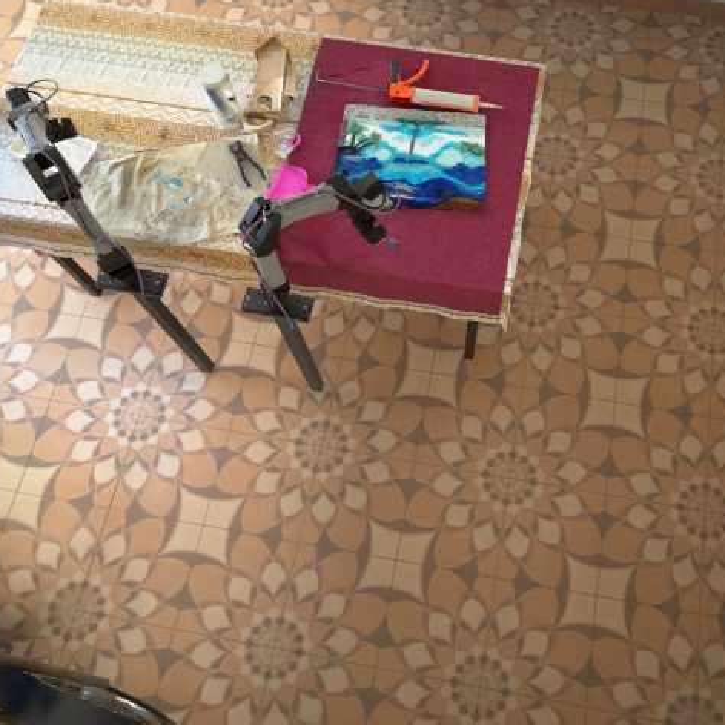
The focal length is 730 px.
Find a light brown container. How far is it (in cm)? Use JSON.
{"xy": [274, 86], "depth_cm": 242.5}
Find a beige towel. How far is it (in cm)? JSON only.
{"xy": [139, 220], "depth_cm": 230.9}
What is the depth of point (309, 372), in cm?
271.8
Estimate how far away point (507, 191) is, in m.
2.337
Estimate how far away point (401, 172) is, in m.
2.356
